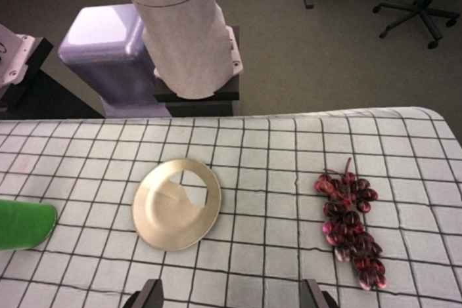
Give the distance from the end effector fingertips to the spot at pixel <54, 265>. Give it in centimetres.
30.5 centimetres.

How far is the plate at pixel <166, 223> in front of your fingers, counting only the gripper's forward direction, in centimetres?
13.6 centimetres.

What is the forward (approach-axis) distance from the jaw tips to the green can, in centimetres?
11.0 centimetres.

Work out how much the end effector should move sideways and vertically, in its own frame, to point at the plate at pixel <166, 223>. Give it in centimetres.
Left by 10.5 centimetres / down by 5.2 centimetres.

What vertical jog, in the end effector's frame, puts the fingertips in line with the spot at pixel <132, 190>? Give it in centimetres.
Down by 1.3 centimetres.

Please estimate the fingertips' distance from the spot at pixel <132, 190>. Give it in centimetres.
24.2 centimetres.

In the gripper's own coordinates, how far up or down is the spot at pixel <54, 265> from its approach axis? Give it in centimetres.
Down by 10.5 centimetres.

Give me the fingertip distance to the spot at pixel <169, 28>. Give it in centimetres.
29.1 centimetres.

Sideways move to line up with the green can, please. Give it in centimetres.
Left by 28.7 centimetres.

